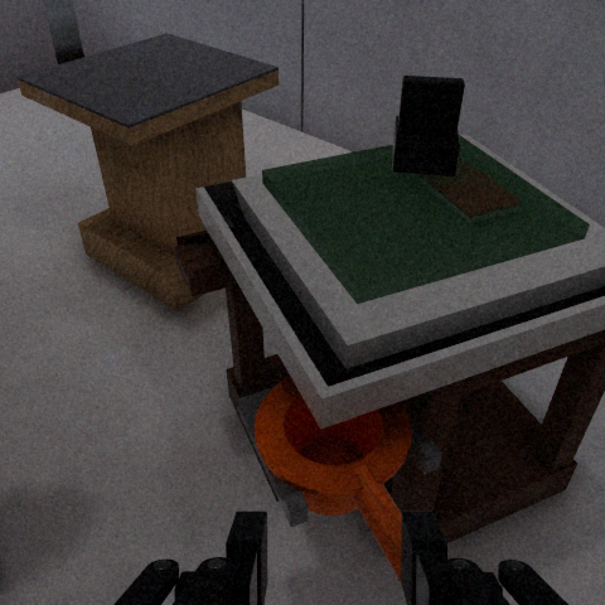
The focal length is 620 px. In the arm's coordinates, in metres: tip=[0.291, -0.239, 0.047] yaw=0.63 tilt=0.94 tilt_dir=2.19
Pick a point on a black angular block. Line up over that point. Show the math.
Black angular block: pixel (434, 100)
Spot straight below the gripper: below the image
Gap right in the image ≈ 0.045 m
Gap up in the image ≈ 0.182 m
Image right, in the arm's axes = (cos(yaw), sin(yaw)) = (cos(0.63), sin(0.63)) = (0.808, 0.589)
Image up, in the arm's axes = (-sin(yaw), cos(yaw)) = (-0.589, 0.808)
Move = gap right × image right + gap up × image up = 0.045 × (0.808, 0.589) + 0.182 × (-0.589, 0.808) = (-0.071, 0.174) m
Goal = tip + move = (0.291, -0.239) + (-0.071, 0.174) = (0.220, -0.065) m
Length of the move = √((-0.071)² + 0.174²) = 0.188 m
Lined up before moving (within 0.02 m)? 0.188 ≥ 0.02, so no
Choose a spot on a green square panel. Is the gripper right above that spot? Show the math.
Green square panel: pixel (417, 217)
Spot straight below the gripper: below the image
Gap right in the image ≈ 0.035 m
Gap up in the image ≈ 0.136 m
Image right, in the arm's axes = (cos(yaw), sin(yaw)) = (cos(0.63), sin(0.63)) = (0.808, 0.589)
Image up, in the arm's axes = (-sin(yaw), cos(yaw)) = (-0.589, 0.808)
Move = gap right × image right + gap up × image up = 0.035 × (0.808, 0.589) + 0.136 × (-0.589, 0.808) = (-0.052, 0.131) m
Goal = tip + move = (0.291, -0.239) + (-0.052, 0.131) = (0.239, -0.108) m
Length of the move = √((-0.052)² + 0.131²) = 0.141 m
Lined up (within 0.02 m)? 0.141 ≥ 0.02, so no
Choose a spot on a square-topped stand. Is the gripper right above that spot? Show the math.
Square-topped stand: pixel (177, 85)
Spot straight below the gripper: below the image
Gap right in the image ≈ -0.090 m
Gap up in the image ≈ 0.296 m
Image right, in the arm's axes = (cos(yaw), sin(yaw)) = (cos(0.63), sin(0.63)) = (0.808, 0.589)
Image up, in the arm's axes = (-sin(yaw), cos(yaw)) = (-0.589, 0.808)
Move = gap right × image right + gap up × image up = -0.090 × (0.808, 0.589) + 0.296 × (-0.589, 0.808) = (-0.247, 0.186) m
Goal = tip + move = (0.291, -0.239) + (-0.247, 0.186) = (0.044, -0.053) m
Length of the move = √((-0.247)² + 0.186²) = 0.309 m
Lined up (within 0.02 m)? 0.309 ≥ 0.02, so no
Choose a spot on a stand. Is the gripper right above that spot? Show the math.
Stand: pixel (552, 310)
Spot straight below the gripper: below the image
Gap right in the image ≈ 0.084 m
Gap up in the image ≈ 0.101 m
Image right, in the arm's axes = (cos(yaw), sin(yaw)) = (cos(0.63), sin(0.63)) = (0.808, 0.589)
Image up, in the arm's axes = (-sin(yaw), cos(yaw)) = (-0.589, 0.808)
Move = gap right × image right + gap up × image up = 0.084 × (0.808, 0.589) + 0.101 × (-0.589, 0.808) = (0.008, 0.131) m
Goal = tip + move = (0.291, -0.239) + (0.008, 0.131) = (0.299, -0.108) m
Length of the move = √(0.008² + 0.131²) = 0.131 m
Lined up (within 0.02 m)? 0.131 ≥ 0.02, so no
